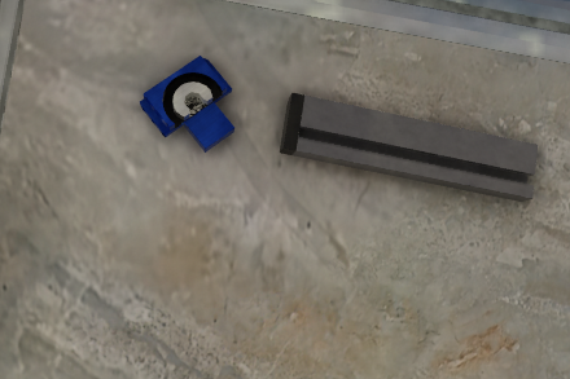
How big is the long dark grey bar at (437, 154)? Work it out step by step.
Real size ≈ 16.0 cm
Endpoints: (283, 122), (534, 174)
Apparent size = sqrt((534 - 283)^2 + (174 - 122)^2) = 256 px
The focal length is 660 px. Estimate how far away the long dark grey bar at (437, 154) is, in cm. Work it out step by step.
Depth = focal length * real size / apparent size = 660 * 16.0 / 256 = 41.2 cm
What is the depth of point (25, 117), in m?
0.38
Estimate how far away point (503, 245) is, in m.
0.41
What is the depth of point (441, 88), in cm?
42.0
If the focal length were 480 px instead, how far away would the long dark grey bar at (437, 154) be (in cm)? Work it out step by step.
Depth = focal length * real size / apparent size = 480 * 16.0 / 256 = 30.0 cm
